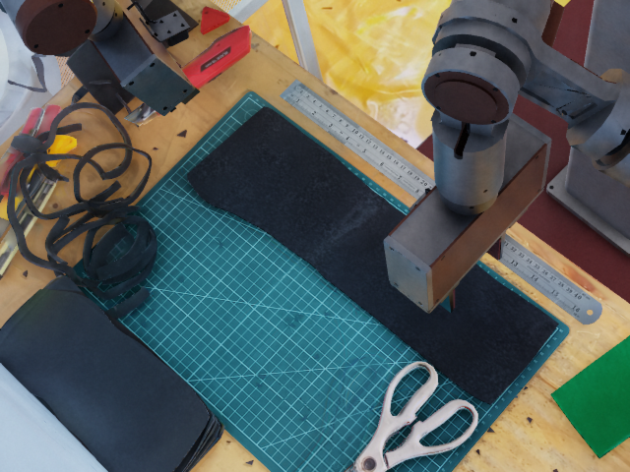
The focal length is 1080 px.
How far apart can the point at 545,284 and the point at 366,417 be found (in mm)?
227

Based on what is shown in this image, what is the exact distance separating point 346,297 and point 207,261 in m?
0.159

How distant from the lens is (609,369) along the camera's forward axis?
104.8 cm

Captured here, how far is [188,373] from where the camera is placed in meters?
1.111

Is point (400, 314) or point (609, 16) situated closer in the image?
point (400, 314)

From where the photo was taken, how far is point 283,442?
1.068 meters

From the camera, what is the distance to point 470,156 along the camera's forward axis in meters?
0.743

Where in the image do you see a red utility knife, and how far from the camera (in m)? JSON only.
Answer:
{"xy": [232, 40], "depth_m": 1.202}

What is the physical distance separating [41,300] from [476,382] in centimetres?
45.5

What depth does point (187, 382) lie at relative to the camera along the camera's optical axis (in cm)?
110.8

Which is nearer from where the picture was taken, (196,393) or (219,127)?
(196,393)

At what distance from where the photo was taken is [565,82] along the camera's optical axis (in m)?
0.720

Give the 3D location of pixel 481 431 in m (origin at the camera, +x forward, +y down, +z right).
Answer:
(1.044, 0.189, 0.162)

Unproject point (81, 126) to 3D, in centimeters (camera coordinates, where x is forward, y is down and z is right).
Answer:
(124.8, -12.7, -27.1)

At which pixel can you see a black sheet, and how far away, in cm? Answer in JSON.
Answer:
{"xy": [264, 186], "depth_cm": 118.0}

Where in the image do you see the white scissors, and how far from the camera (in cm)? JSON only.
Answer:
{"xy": [419, 431], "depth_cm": 104.1}

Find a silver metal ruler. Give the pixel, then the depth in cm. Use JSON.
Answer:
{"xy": [373, 156], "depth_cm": 118.1}

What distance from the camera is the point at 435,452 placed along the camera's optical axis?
1032 mm

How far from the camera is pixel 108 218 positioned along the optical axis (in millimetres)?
1187

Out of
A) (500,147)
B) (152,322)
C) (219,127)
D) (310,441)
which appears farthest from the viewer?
(219,127)

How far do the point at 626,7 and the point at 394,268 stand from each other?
0.501 meters
